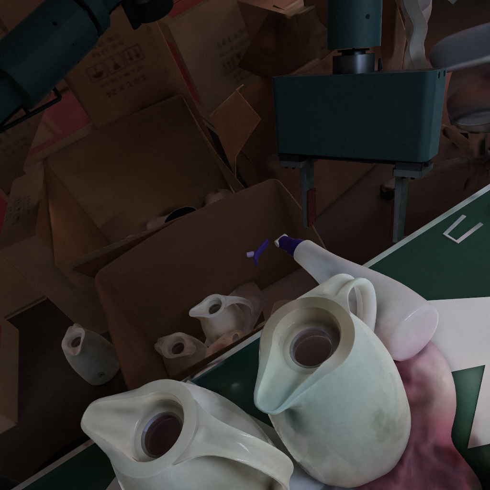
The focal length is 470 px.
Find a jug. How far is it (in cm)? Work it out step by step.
Position in the image: (219, 312)
Edges: (202, 329), (244, 298)
Size in the image = sqrt((244 - 202)**2 + (329 - 298)**2) = 52 px
Physical size ~ 16.8 cm
Depth = focal length * physical size / size in the image = 470 * 16.8 / 52 = 151.8 cm
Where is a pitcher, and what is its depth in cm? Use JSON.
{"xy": [333, 425], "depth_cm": 42.4}
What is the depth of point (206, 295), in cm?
159.4
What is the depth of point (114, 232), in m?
2.049
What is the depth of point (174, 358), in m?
1.388
